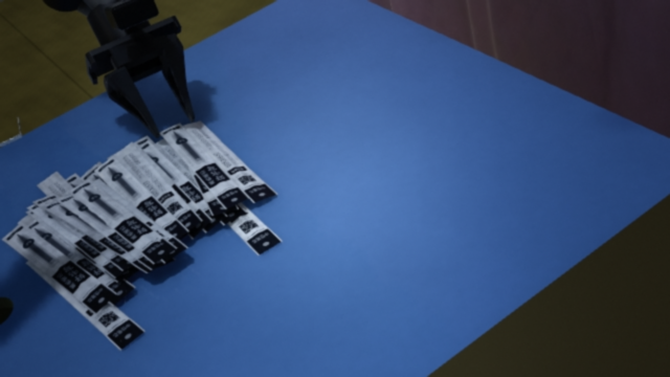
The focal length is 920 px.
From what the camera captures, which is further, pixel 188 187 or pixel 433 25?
pixel 433 25

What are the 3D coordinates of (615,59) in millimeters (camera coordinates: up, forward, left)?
(253, 1804, -547)

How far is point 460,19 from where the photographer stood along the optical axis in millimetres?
2229

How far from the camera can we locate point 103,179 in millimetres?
938

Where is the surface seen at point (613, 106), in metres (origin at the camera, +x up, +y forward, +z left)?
(0.168, 1.884, -0.569)

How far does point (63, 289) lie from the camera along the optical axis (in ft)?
2.723

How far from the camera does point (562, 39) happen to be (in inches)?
74.19

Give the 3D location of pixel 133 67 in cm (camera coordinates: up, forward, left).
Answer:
(12.9, 98.6, 21.5)

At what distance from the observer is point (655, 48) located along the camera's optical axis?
1.729 m

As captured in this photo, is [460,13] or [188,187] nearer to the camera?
[188,187]

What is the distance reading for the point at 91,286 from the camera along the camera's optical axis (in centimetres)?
81.6

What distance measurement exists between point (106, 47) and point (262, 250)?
28.7 cm

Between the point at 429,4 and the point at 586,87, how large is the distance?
51.4 cm

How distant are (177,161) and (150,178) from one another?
37 millimetres

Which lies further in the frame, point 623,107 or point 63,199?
point 623,107

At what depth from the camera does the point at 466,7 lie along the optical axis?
2.188 meters

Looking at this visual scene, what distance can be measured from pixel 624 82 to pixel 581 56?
4.40 inches

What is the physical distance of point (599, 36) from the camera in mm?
1816

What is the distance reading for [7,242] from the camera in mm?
900

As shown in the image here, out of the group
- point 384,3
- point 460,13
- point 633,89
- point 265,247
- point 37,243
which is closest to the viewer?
point 265,247

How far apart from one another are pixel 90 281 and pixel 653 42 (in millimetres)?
1263

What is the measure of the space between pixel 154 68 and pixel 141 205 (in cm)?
18.5

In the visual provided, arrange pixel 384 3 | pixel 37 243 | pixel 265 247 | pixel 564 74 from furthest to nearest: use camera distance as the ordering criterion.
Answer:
pixel 384 3
pixel 564 74
pixel 37 243
pixel 265 247
